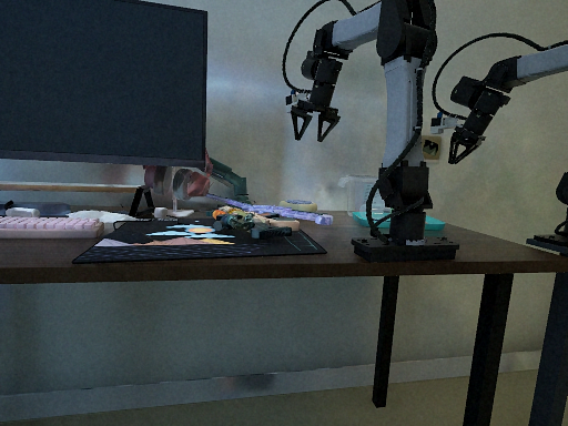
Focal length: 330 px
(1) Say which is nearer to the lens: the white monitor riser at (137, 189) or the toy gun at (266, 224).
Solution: The toy gun
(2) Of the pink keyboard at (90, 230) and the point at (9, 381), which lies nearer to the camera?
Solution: The pink keyboard at (90, 230)
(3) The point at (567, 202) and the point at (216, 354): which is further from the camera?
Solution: The point at (216, 354)
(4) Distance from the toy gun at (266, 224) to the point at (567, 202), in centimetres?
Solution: Roughly 67 cm
